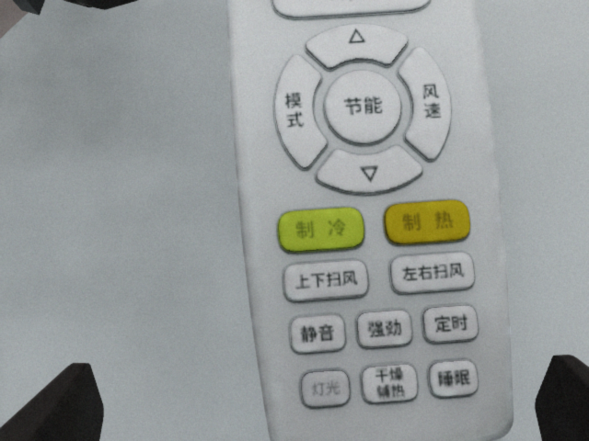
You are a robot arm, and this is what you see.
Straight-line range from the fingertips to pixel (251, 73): 6.0 cm.
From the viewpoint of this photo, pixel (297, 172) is 10.9 cm away.
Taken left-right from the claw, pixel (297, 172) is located 0.3 cm left.
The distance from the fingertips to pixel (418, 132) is 5.0 cm.
